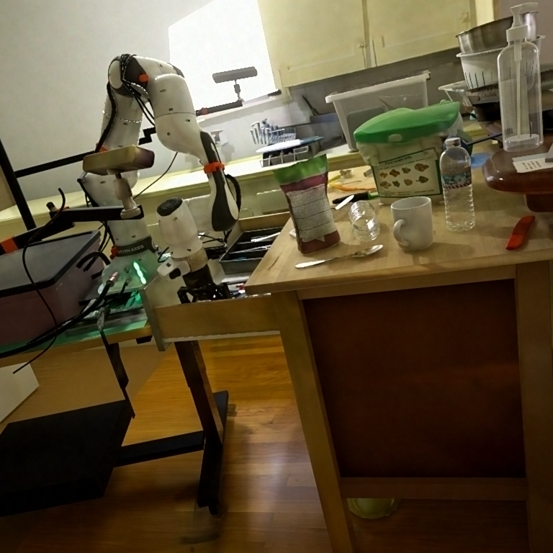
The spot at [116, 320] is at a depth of 1.49 m.
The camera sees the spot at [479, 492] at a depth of 1.32 m.
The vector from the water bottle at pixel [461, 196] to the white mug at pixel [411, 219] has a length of 0.14 m.
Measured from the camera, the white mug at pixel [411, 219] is 1.07 m away.
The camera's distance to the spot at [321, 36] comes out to 2.41 m.
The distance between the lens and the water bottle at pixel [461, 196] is 1.11 m.
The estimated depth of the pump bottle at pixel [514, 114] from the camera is 1.03 m.
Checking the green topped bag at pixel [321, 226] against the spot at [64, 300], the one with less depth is the green topped bag at pixel [321, 226].
